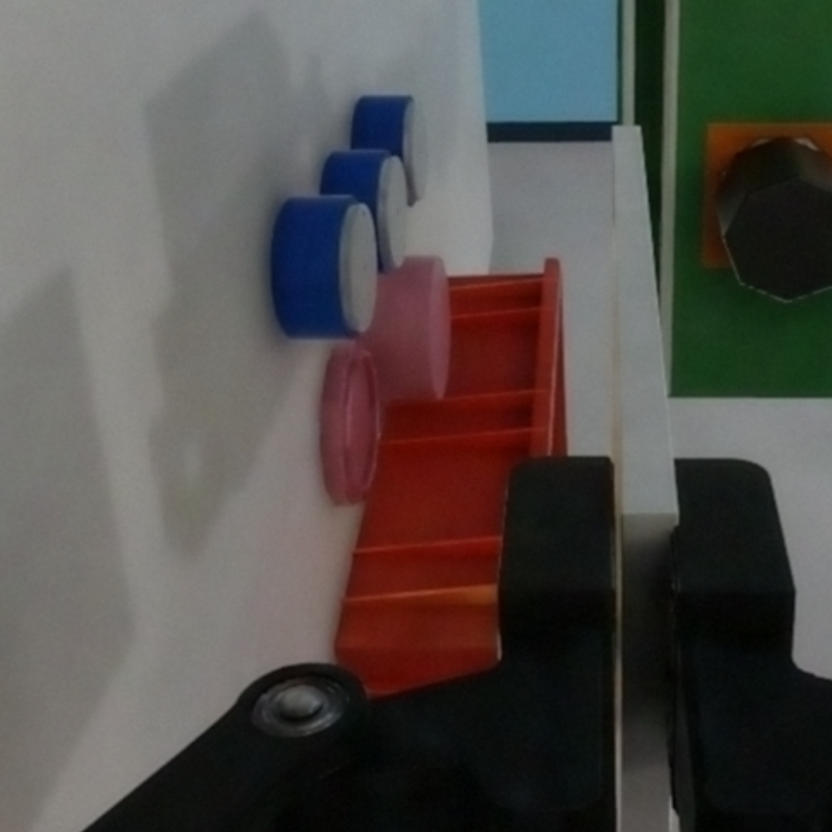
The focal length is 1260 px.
Operator: What's the remaining forward stroke to the short blue cylinder near column 302, row 266? Measure in centimetres.
Robot: 25.2 centimetres
Operator: What's the remaining forward stroke to the black cylinder near column 794, row 223? Measure in centimetres.
Robot: 11.3 centimetres
Operator: What's the remaining forward stroke to the shallow pink dish near column 349, row 408? Measure in centimetres.
Robot: 29.7 centimetres
Operator: Does aligning the hand with the short blue cylinder near column 302, row 266 involve moving right? Reply YES or NO.
Robot: NO
Operator: Is the black cylinder near column 794, row 223 left or right of the gripper, and by how much? Measure in centimetres.
Robot: 2.9 centimetres right
Operator: Tell me the sideways offset of the shallow pink dish near column 349, row 408 relative to the end effector. Measure in centimetres.
Robot: 8.9 centimetres left
